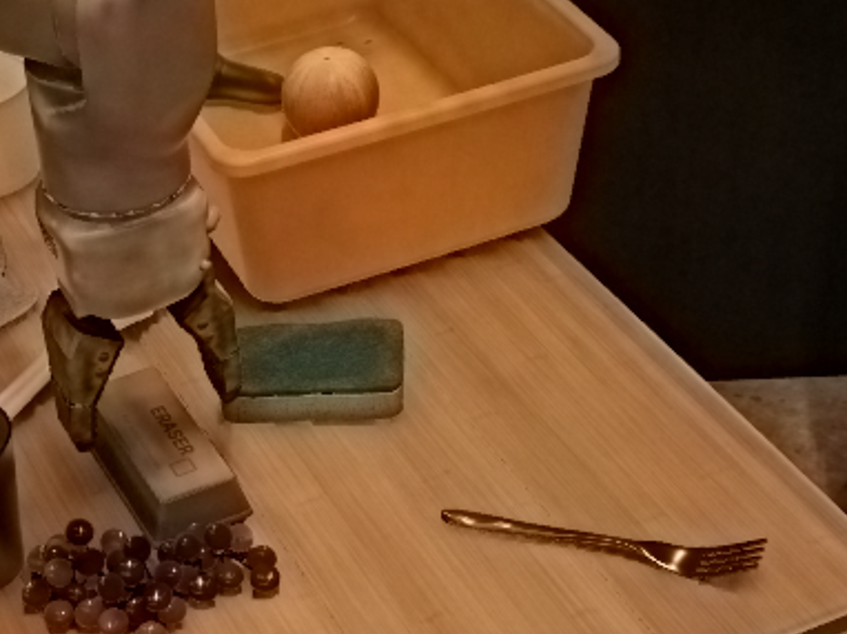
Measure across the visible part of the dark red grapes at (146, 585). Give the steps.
Real size: about 14.0 cm
Endpoints: (28, 582), (273, 589)
Size in the image = sqrt((273 - 28)^2 + (589 - 582)^2) = 245 px
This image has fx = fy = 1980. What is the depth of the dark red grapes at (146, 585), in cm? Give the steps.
Distance = focal length * real size / size in the image = 1980 * 14.0 / 245 = 113.1 cm
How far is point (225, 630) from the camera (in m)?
1.110
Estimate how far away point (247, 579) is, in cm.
114.0
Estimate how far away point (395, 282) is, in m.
1.347
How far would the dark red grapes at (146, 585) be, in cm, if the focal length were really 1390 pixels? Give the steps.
Distance = focal length * real size / size in the image = 1390 * 14.0 / 245 = 79.4 cm
